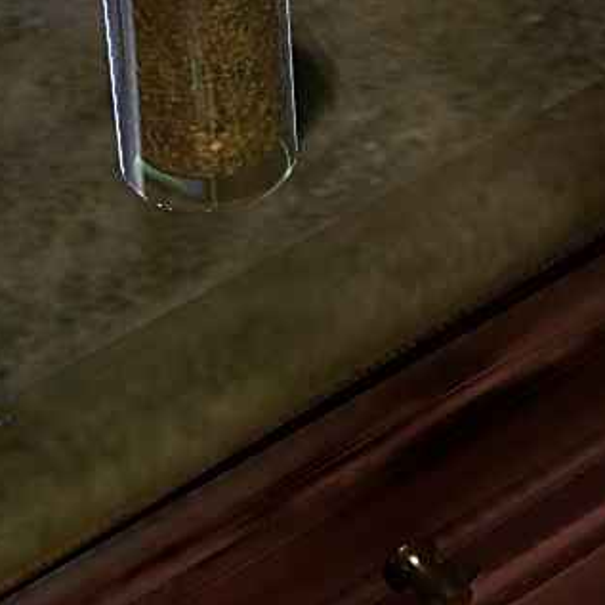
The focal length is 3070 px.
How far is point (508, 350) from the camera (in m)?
0.797
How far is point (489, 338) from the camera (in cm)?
80.0
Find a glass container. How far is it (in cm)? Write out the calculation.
Position in the image: (222, 102)
Edge pixels: (110, 63), (291, 46)
Apparent size = sqrt((291 - 110)**2 + (63 - 46)**2) = 182 px
Physical size ~ 4.3 cm
Depth = focal length * physical size / apparent size = 3070 * 4.3 / 182 = 72.5 cm
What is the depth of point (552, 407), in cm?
81.2
